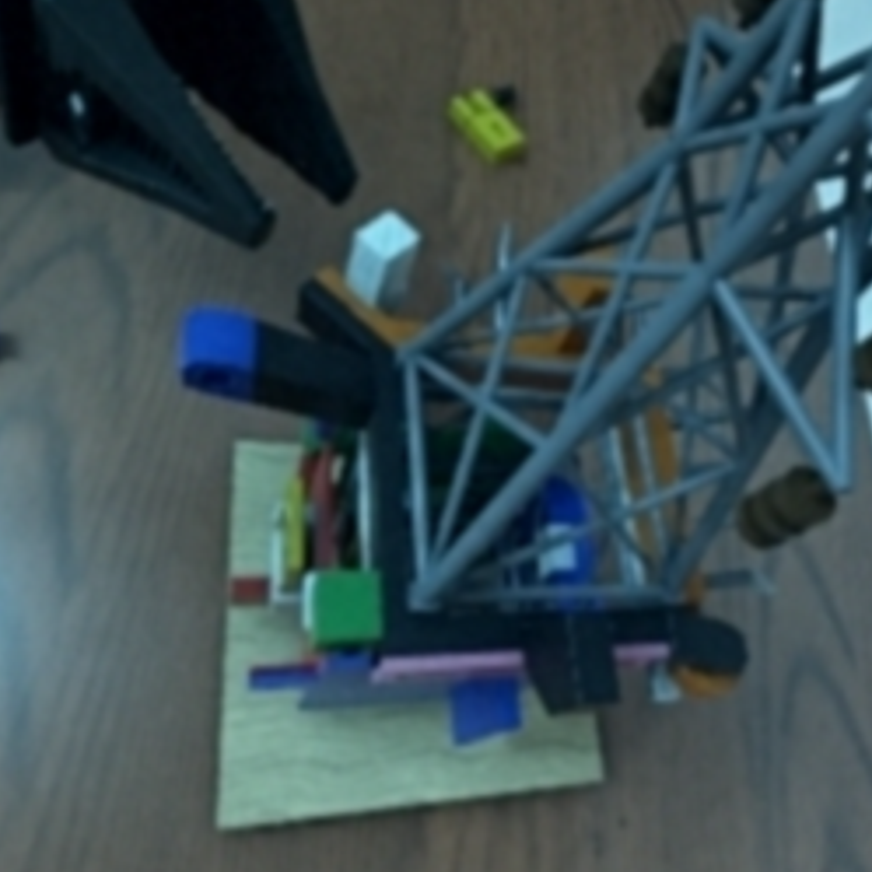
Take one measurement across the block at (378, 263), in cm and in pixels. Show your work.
True size: about 3.1 cm
Edges: (365, 303), (395, 214)
Size in the image = sqrt((395 - 365)^2 + (303 - 214)^2) = 94 px
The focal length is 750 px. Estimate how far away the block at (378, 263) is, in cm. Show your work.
Depth = focal length * true size / size in the image = 750 * 3.1 / 94 = 24.7 cm
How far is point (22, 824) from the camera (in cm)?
31.9
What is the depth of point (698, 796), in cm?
43.0
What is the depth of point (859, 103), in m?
0.102
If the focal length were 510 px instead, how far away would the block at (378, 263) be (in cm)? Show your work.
Depth = focal length * true size / size in the image = 510 * 3.1 / 94 = 16.8 cm
